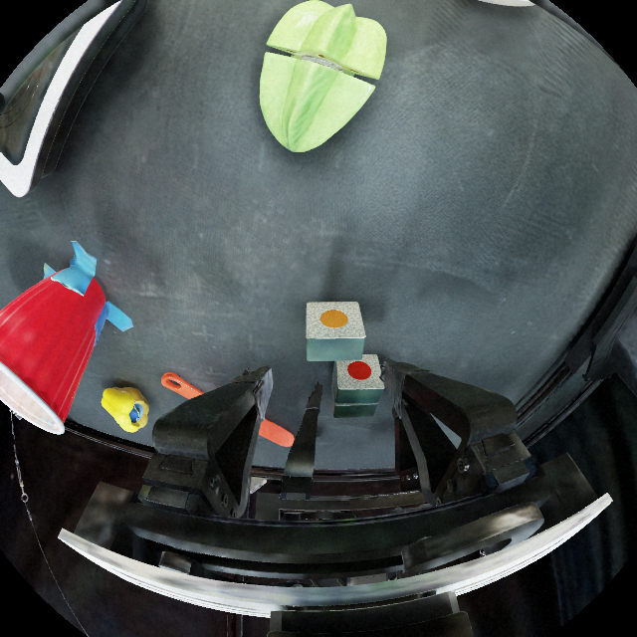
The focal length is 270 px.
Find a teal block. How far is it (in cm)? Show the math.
Location: (333, 322)
Edge pixels: (335, 301), (335, 361)
Size in the image = 361 - 301 = 60 px
Actual size: about 4.2 cm
Distance from the camera = focal length * actual size / size in the image = 270 * 4.2 / 60 = 18.9 cm
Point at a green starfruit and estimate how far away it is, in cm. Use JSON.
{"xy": [337, 42], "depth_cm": 6.2}
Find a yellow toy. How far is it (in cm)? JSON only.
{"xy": [123, 406], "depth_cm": 23.2}
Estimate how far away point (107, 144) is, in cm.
10.7
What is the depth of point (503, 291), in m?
0.187
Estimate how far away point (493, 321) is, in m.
0.209
